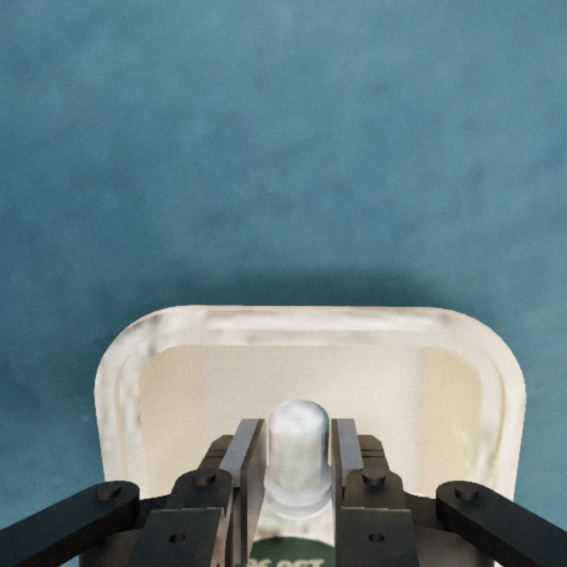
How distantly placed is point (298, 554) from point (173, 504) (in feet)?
0.231

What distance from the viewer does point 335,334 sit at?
15.5 cm

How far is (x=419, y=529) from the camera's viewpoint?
4.11 inches

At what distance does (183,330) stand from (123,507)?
0.195ft

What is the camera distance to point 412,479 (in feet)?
0.700

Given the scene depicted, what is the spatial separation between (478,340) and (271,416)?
0.062 metres

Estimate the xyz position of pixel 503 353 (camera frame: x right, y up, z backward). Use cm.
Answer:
(6.4, -2.1, -15.0)

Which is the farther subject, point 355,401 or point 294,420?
point 355,401

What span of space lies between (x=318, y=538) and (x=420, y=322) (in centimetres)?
7.2

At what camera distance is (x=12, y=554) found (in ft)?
0.302

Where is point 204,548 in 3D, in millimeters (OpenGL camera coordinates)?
(-12, -40, -83)

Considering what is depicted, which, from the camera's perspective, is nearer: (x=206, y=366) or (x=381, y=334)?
(x=381, y=334)

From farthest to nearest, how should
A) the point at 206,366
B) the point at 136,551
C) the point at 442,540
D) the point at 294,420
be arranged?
the point at 206,366 → the point at 294,420 → the point at 442,540 → the point at 136,551

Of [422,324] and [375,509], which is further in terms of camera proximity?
[422,324]

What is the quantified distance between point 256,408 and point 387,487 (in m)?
0.104

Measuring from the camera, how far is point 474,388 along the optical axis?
6.37 inches

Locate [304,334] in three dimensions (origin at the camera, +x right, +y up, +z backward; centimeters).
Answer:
(0.6, -1.6, -15.6)

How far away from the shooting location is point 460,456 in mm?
175

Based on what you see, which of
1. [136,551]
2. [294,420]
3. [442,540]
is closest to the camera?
[136,551]

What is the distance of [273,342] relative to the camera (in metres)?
0.158

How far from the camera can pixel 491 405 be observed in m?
0.159

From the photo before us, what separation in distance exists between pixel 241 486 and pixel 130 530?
1.01 inches

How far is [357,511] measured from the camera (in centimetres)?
9.2
